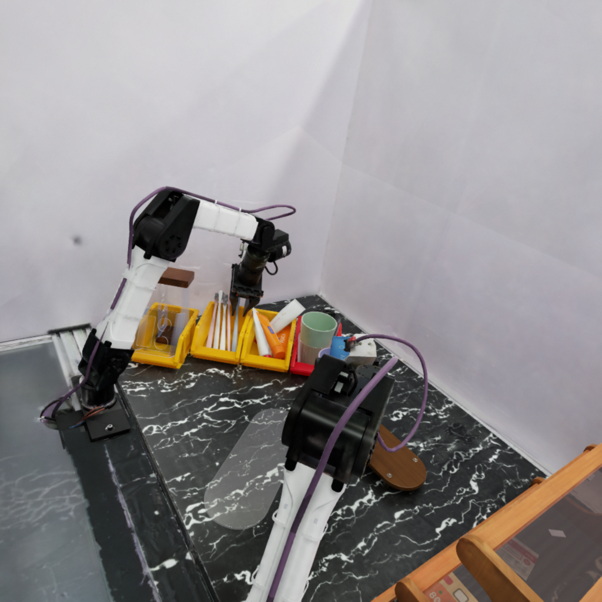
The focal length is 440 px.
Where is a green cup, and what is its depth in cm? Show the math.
Pixel: (313, 325)
Endpoints: (301, 324), (333, 335)
Size in pixels = sqrt((333 - 301)^2 + (335 - 324)^2) = 34 px
Real size: about 8.1 cm
Distance from the camera = focal length * real size / size in pixels = 440 * 8.1 / 34 = 104.8 cm
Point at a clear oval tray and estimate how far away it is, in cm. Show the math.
Pixel: (246, 468)
Endpoints: (230, 452), (280, 485)
Size in pixels = sqrt((280 - 230)^2 + (485 - 452)^2) = 60 px
Real size: about 11.8 cm
Distance from the camera = focal length * real size / size in pixels = 440 * 11.8 / 60 = 86.5 cm
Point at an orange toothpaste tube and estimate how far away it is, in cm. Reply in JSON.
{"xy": [273, 341], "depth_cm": 109.4}
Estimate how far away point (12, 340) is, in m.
1.062
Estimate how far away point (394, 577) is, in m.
0.689
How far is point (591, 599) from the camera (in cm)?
39.4
